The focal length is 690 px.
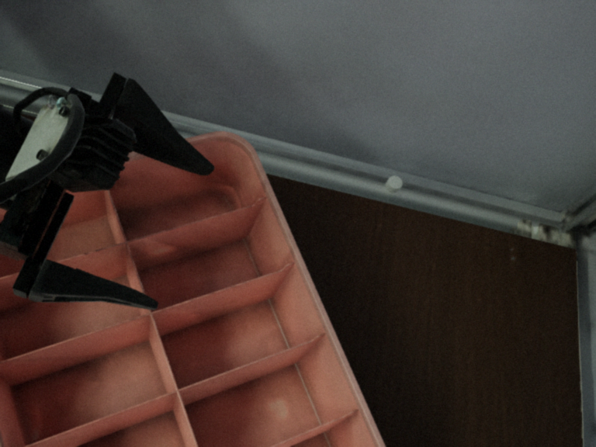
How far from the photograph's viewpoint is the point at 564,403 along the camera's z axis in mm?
605

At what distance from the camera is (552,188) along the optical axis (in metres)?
0.725

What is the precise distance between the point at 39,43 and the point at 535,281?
20.36 inches

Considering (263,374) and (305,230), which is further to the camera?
(305,230)

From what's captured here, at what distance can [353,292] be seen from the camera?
0.610 m

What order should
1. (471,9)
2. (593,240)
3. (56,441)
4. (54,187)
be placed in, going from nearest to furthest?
(54,187) → (56,441) → (471,9) → (593,240)

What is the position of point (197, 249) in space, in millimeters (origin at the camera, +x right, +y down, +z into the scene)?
(-86, 22, 586)

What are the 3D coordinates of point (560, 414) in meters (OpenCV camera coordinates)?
(0.229, 0.166, 0.600)

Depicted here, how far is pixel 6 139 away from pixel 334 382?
28.2cm

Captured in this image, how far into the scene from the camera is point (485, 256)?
65.3 centimetres

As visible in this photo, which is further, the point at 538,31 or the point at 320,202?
the point at 320,202

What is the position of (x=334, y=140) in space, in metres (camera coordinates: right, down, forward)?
(0.038, -0.085, 0.709)

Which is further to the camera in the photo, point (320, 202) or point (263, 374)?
point (320, 202)

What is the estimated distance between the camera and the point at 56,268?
0.389m

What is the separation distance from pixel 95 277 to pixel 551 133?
44.4 cm

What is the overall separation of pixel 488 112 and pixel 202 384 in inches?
13.95

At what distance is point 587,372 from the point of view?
646mm

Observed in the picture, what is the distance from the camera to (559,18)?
0.520m

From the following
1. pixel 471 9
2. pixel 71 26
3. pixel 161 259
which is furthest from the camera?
pixel 71 26

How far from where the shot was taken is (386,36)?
566 millimetres

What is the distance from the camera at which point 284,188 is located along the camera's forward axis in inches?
25.22

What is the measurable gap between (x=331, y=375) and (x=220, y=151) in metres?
0.203

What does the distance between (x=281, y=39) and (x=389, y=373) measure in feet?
0.979
